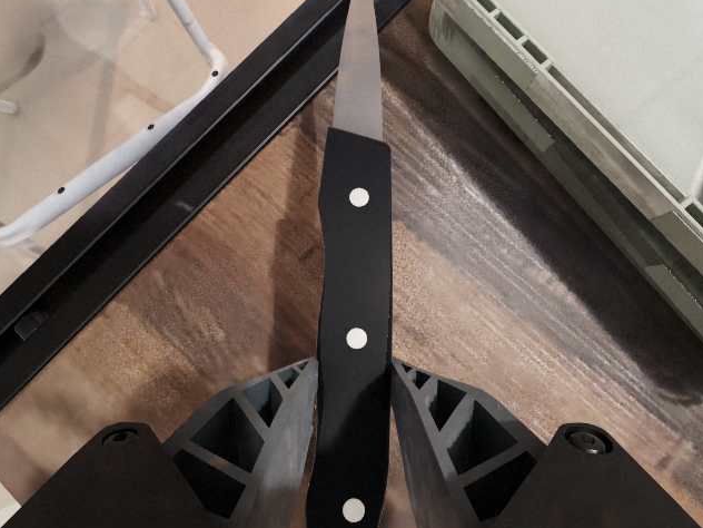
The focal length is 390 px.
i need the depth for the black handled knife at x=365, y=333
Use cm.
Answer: 11 cm.
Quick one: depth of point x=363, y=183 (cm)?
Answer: 12 cm.
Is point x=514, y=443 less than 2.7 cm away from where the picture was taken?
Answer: Nope.
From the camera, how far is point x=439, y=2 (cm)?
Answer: 16 cm.
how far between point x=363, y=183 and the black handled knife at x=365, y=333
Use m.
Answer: 0.04 m.
